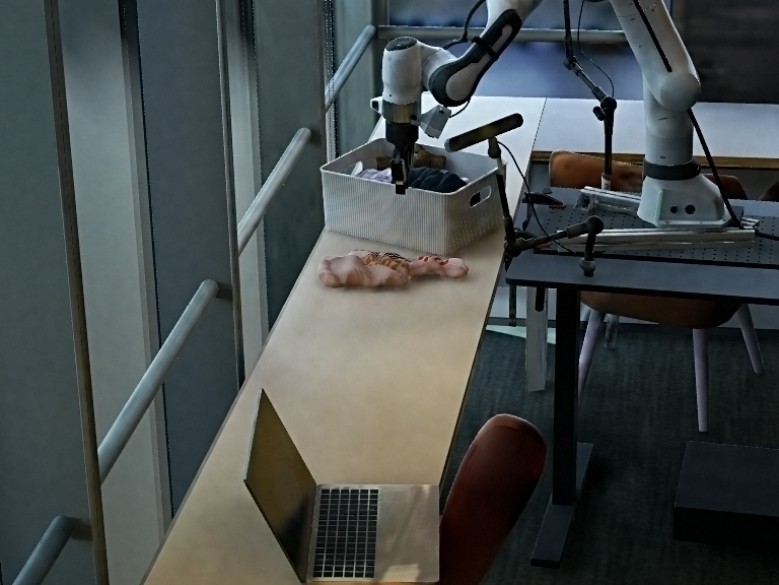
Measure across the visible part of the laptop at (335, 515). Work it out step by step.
Real size ≈ 37.2 cm
Endpoints: (245, 465), (439, 573)
Size in the image = √((439 - 245)² + (573 - 465)²) = 222 px
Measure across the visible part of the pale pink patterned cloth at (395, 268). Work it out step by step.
Real size ≈ 34.4 cm
Endpoints: (318, 268), (468, 268)
Size in the image = 468 - 318 = 150 px
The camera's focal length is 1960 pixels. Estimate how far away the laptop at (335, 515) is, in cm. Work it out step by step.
Depth = focal length × real size / size in the image = 1960 × 37.2 / 222 = 328.4 cm
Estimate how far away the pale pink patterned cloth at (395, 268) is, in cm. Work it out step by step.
Depth = focal length × real size / size in the image = 1960 × 34.4 / 150 = 449.5 cm
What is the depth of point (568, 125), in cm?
550.8
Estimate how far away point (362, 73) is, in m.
5.933
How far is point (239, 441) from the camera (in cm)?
376.6
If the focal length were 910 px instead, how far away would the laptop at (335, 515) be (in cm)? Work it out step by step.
Depth = focal length × real size / size in the image = 910 × 37.2 / 222 = 152.5 cm
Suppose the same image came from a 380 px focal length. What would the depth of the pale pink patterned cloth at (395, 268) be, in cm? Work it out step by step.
Depth = focal length × real size / size in the image = 380 × 34.4 / 150 = 87.1 cm
